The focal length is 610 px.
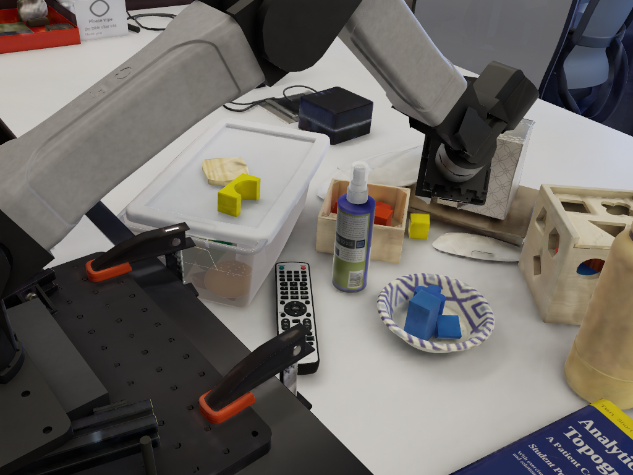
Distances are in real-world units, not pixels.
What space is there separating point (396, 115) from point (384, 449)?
936 millimetres

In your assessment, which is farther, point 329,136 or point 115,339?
point 329,136

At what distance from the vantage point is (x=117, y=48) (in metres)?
1.723

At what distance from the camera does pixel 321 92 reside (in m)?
1.320

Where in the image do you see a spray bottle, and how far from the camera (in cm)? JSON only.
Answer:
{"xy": [360, 219], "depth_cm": 78.6}

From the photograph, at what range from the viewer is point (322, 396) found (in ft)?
2.288

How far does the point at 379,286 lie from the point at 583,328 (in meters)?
0.282

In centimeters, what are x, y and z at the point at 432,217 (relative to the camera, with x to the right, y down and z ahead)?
(19.9, -3.4, 103.7)

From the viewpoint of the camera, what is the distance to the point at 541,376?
74.2 cm

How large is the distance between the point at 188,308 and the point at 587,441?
42.1 centimetres

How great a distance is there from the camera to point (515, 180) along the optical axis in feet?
3.131

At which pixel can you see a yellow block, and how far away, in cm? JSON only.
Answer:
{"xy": [421, 225], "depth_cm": 96.9}

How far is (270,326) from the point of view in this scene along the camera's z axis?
0.790 meters

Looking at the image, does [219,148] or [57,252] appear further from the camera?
[219,148]

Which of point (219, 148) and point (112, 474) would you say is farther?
point (219, 148)

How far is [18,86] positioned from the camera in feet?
4.729

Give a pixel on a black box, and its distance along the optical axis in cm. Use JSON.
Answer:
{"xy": [345, 111], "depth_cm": 124.2}

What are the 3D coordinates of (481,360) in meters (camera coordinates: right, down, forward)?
(0.208, 0.154, 0.761)

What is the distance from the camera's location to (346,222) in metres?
0.793

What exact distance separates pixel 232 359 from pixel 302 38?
27.8 centimetres
